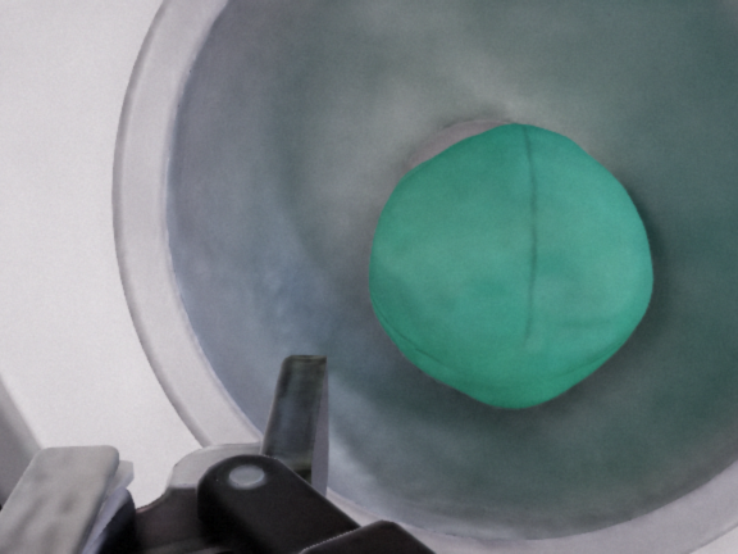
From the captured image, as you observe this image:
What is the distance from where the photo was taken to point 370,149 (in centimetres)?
25.8

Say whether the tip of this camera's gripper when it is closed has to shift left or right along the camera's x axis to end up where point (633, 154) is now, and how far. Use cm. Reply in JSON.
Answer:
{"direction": "right", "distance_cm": 3.7}

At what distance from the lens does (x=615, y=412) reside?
0.237 meters

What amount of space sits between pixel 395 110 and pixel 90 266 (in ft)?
0.311

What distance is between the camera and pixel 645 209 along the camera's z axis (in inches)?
9.96

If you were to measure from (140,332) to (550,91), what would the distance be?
0.126 metres

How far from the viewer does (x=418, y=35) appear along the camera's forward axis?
0.248 m

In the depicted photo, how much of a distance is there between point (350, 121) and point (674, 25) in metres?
0.083

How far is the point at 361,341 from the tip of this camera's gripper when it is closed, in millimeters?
86

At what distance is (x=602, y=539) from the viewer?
0.654 ft

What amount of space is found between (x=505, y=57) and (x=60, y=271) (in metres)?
0.126

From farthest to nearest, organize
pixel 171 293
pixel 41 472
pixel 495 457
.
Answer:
1. pixel 495 457
2. pixel 171 293
3. pixel 41 472

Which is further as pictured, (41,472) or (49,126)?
(49,126)

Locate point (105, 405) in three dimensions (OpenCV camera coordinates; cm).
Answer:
(-5.5, 2.7, 20.2)

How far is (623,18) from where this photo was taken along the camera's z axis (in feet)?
0.783

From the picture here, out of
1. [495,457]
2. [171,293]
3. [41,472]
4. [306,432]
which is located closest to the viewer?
[41,472]

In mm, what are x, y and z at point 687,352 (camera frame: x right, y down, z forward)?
(78, 18, 236)

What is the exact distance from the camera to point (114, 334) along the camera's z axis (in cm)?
20.1

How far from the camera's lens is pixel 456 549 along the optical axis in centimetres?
20.0

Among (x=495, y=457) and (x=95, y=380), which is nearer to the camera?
(x=95, y=380)

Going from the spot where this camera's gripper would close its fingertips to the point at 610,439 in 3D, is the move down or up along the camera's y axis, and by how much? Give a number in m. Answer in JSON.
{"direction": "down", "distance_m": 0.020}

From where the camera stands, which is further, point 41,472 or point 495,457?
point 495,457

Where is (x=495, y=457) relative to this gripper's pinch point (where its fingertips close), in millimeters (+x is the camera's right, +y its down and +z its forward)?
(-1, 25, 63)

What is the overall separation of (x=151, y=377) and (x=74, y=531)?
0.105 meters

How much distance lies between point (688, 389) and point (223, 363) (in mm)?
110

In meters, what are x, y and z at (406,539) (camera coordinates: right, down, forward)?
(0.004, 0.026, 0.096)

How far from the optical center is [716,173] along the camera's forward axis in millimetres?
240
